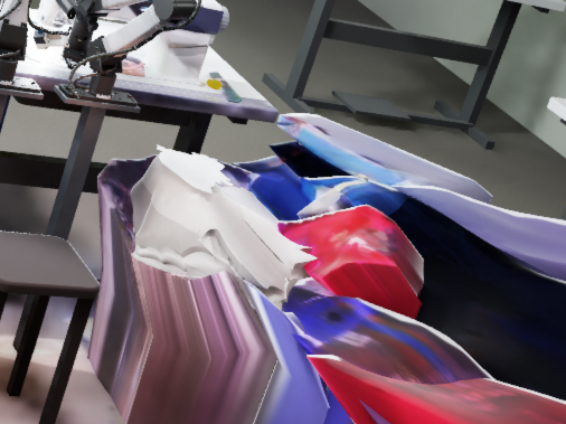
**Question:** If I'm looking through this camera, how far away is pixel (241,166) in meters?
**Answer:** 4.75 meters

**Question:** Along the viewing direction, how far away is pixel (443,364) in meters?
**Answer:** 4.12 meters

**Question:** quick check: the stool near (27,265) or pixel (242,99) closer to cam?
**Answer:** the stool near (27,265)

**Question:** Distance of the striped mauve block near (148,352) relative to the stool near (27,265) in meters?
**Answer:** 0.46 meters

**Question:** Distance of the crumpled white cloth near (251,250) from the lens in meters?
**Answer:** 4.29 meters

